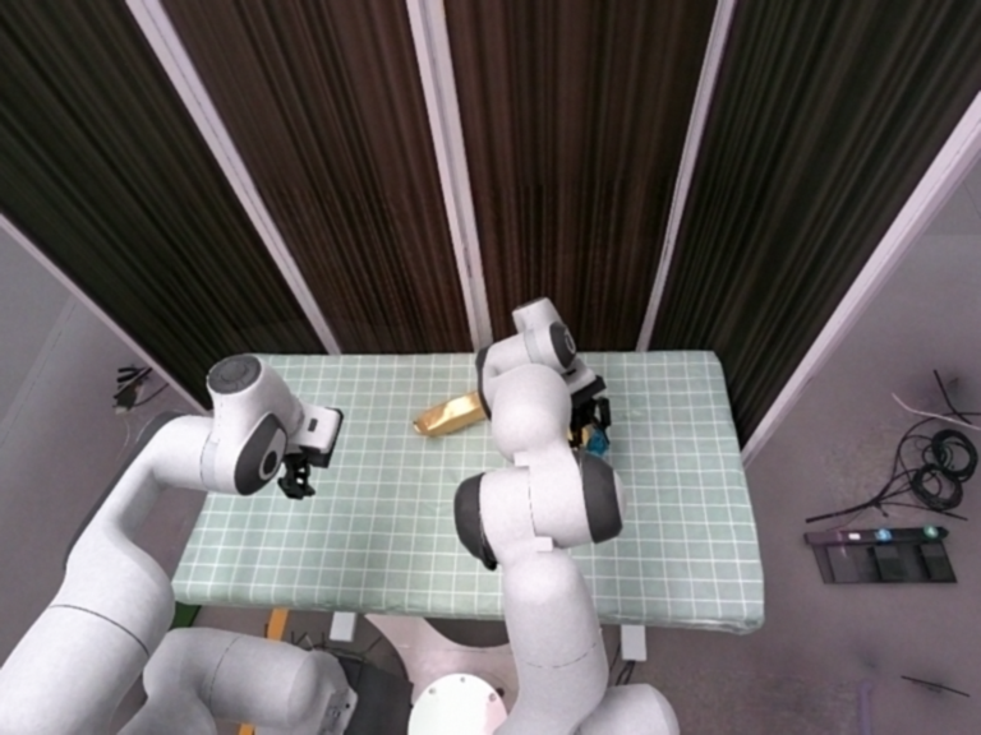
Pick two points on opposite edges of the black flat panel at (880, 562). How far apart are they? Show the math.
Actual span ≈ 16.2 cm
Endpoints: (880, 529), (881, 583)
Span in pixels = sqrt((881 - 880)^2 + (583 - 529)^2) = 54 px
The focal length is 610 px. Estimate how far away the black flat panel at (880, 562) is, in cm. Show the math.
Distance from the camera = focal length * actual span / span in pixels = 610 * 16.2 / 54 = 183.0 cm
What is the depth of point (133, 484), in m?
0.745
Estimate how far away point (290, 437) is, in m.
0.893
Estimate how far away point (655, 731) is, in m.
0.765
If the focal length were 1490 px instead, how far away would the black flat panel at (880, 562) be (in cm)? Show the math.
Distance from the camera = focal length * actual span / span in pixels = 1490 * 16.2 / 54 = 447.0 cm
